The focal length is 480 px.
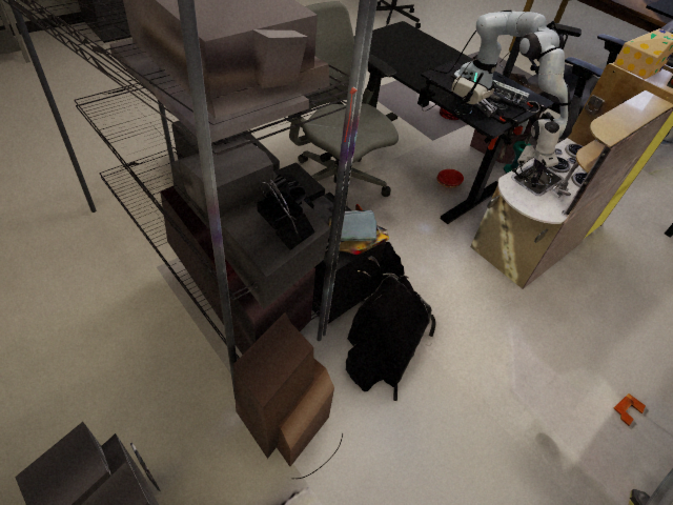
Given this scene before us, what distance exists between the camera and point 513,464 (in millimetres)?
2090

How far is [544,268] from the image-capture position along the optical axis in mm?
2778

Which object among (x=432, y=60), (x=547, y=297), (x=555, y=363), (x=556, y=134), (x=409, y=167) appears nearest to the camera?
(x=556, y=134)

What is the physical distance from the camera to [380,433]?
2.123 meters

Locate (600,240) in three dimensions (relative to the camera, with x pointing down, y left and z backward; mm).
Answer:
(-78, -1696, -3088)

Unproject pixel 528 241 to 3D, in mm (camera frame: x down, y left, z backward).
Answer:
(-59, -1025, -2573)

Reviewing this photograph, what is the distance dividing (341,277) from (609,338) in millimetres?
1529

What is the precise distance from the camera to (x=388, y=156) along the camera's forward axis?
11.370ft

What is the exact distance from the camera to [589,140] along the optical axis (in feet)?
8.893

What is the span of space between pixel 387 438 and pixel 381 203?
1.518m

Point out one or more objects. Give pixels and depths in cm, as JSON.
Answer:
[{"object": "spotted box", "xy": [659, 46], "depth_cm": 232.7}, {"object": "backpack", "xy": [396, 322], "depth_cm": 214.7}, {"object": "red plate", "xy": [450, 178], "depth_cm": 332.4}, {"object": "orange bracket", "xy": [625, 402], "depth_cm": 232.6}]

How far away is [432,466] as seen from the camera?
2052 millimetres

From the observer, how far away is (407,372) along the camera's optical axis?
233.4cm

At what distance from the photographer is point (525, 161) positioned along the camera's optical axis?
7.782ft

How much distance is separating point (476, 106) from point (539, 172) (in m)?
0.526

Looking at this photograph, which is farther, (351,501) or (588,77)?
(588,77)

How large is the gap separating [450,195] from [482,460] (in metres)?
1.735
